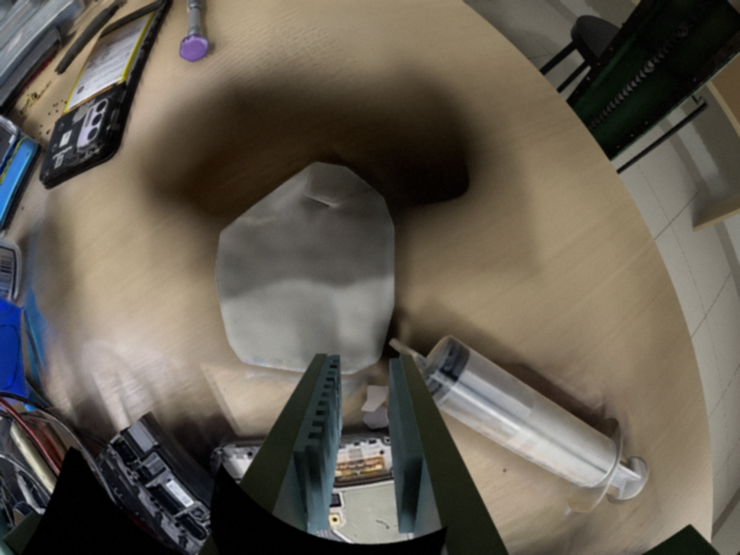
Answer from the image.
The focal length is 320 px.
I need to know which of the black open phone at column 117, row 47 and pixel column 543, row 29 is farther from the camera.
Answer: Pixel column 543, row 29
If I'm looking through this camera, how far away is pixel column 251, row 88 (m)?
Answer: About 0.131 m
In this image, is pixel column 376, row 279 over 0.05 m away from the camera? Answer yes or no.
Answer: Yes
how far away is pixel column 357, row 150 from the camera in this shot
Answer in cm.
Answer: About 12.4 cm
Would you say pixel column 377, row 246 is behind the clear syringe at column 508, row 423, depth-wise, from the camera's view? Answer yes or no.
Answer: Yes
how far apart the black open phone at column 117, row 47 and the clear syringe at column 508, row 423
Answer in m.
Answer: About 0.308 m
